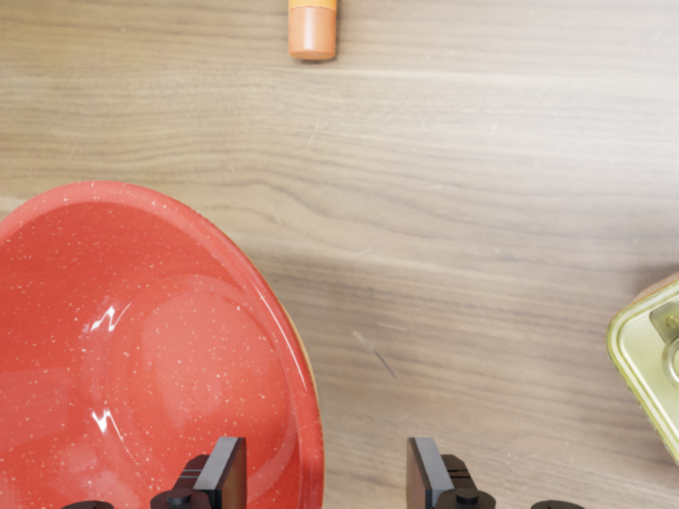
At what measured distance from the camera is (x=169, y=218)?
0.213 metres

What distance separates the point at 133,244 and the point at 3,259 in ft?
0.148

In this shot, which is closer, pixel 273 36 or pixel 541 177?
pixel 541 177

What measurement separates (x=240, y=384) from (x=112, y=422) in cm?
6.7

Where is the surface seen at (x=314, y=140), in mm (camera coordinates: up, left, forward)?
(70, 15, 431)

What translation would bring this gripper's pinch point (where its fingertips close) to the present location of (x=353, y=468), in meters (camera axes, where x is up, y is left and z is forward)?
(-0.072, -0.012, 0.247)

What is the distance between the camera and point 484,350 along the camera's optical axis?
39.4cm

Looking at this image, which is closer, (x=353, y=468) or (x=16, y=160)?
(x=353, y=468)

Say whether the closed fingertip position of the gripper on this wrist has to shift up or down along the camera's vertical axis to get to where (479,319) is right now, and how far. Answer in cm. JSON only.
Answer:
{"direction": "up", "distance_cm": 2.4}

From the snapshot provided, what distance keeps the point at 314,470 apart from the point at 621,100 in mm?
253

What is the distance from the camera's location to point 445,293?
1.317 ft

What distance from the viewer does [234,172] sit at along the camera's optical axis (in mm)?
459

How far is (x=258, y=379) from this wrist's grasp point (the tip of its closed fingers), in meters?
0.084

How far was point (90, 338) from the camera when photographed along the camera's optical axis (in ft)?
0.963

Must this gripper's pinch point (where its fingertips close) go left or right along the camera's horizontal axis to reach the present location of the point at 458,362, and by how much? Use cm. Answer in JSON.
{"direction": "right", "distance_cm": 7.1}

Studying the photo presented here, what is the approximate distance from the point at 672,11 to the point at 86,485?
13.35 inches

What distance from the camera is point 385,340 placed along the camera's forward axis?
0.420m

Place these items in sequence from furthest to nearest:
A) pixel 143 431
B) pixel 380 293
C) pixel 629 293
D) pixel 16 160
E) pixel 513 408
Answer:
pixel 16 160 → pixel 380 293 → pixel 513 408 → pixel 629 293 → pixel 143 431

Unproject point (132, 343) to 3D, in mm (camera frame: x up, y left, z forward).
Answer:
(-37, 86, 295)

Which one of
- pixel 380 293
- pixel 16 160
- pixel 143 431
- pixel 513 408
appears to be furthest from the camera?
pixel 16 160

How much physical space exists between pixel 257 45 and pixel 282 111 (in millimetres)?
45

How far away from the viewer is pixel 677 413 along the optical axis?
0.892 ft

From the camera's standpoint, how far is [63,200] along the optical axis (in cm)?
23.1

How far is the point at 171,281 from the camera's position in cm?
28.1

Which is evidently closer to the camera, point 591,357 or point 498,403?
point 591,357

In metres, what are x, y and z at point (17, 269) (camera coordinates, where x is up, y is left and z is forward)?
(-0.005, 0.118, 0.259)

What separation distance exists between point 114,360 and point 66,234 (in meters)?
0.068
